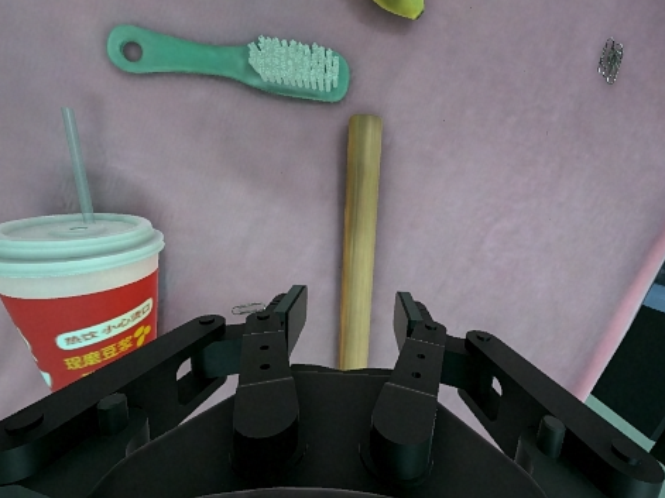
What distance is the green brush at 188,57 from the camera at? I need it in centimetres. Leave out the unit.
22.0
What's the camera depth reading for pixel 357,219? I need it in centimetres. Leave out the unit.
21.5
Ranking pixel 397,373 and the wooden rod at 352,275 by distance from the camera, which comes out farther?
wooden rod at 352,275
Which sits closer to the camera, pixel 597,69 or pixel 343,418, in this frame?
pixel 343,418
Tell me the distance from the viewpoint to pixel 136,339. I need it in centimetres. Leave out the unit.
21.7
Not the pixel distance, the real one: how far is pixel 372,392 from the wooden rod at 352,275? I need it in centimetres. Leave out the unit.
15.1
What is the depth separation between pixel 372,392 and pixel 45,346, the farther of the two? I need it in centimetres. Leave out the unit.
11.9
